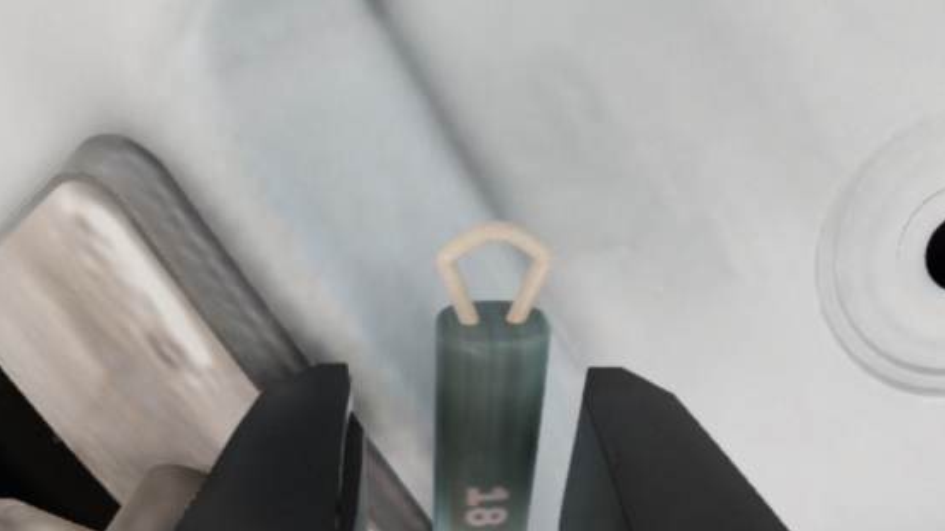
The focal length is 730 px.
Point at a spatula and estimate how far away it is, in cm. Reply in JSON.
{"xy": [499, 425], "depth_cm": 8.6}
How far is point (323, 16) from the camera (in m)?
0.109
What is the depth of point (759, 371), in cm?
14.2
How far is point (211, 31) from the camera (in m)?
0.083
